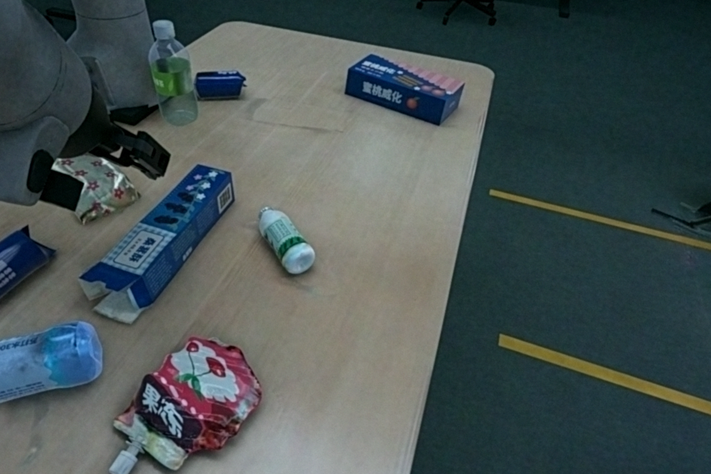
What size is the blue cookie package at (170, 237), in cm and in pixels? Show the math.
Physical span ≈ 24.3 cm
Opposite edges: (93, 310), (232, 181)
Apparent span = sqrt((232 - 93)^2 + (310 - 181)^2) = 190 px
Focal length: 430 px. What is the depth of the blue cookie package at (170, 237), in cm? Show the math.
Depth = focal length * physical span / apparent span = 430 * 24.3 / 190 = 55.0 cm
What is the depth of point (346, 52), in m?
1.019
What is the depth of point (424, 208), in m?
0.637
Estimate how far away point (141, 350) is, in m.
0.457
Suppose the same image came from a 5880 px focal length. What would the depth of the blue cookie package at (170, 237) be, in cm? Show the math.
Depth = focal length * physical span / apparent span = 5880 * 24.3 / 190 = 752.0 cm
